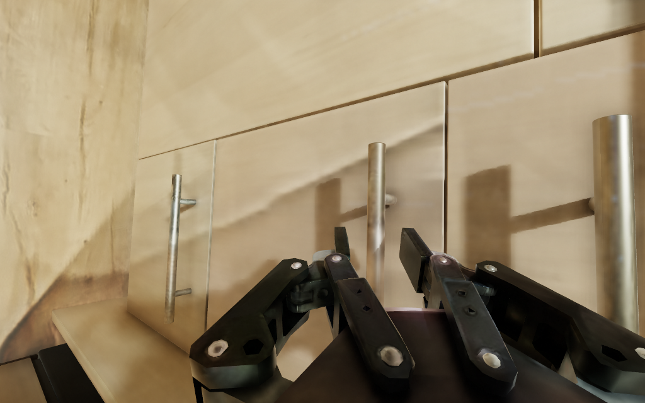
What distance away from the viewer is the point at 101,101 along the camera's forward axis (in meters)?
0.582

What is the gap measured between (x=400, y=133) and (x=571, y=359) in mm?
161

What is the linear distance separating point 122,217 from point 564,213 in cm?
75.5

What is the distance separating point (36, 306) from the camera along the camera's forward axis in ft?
1.653

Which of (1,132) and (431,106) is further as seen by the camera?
(1,132)

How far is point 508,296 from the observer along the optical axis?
4.58 inches

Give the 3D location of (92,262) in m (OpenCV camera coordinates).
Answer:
(-0.493, 0.130, 0.568)

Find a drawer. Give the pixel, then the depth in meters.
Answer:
[186, 233], 0.401 meters

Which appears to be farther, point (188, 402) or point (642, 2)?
point (188, 402)

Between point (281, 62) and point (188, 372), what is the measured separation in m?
0.395

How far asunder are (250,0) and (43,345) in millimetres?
715

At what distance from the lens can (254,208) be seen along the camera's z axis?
0.308 m

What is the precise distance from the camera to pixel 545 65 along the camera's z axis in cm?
15.5

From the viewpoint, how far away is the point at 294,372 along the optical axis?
0.256 meters

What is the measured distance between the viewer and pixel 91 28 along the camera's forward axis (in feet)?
1.867

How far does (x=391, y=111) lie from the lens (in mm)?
212

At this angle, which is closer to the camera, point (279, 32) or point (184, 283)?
point (279, 32)

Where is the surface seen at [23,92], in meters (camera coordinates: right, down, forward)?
(-0.553, -0.202, 0.492)
